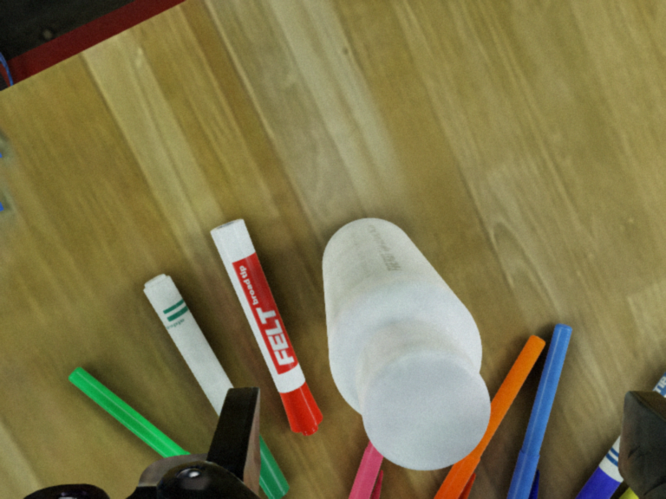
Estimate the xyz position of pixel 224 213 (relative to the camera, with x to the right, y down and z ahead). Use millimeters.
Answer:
(-56, -19, 337)

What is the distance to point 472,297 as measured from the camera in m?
0.350

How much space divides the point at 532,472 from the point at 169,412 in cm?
20.2

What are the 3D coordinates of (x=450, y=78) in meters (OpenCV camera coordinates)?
(0.059, -0.086, 0.327)

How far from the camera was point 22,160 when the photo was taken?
32.9cm

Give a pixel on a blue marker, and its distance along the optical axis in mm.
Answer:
(547, 385), 350 mm

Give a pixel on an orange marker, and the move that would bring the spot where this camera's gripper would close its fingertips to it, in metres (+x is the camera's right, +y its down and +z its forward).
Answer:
(537,346), offset (0.084, 0.012, 0.179)

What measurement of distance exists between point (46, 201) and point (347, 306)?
0.657 feet

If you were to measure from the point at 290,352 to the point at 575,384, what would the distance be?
15.9cm

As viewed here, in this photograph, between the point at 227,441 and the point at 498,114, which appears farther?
the point at 498,114

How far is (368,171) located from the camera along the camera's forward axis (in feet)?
1.099

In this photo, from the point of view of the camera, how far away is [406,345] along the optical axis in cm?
17.2

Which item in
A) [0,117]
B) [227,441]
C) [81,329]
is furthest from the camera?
[81,329]

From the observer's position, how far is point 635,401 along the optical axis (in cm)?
14.7

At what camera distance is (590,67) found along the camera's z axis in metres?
0.328

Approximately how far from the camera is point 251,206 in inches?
13.27

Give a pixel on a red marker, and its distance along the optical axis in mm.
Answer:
(249, 288), 327 mm

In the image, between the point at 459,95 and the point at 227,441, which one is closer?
the point at 227,441

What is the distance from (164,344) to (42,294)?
0.225 ft

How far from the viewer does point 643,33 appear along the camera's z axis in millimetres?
325

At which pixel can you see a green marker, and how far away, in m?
(146,432), 0.349 m

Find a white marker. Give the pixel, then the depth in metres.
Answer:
(166, 299), 0.330 metres
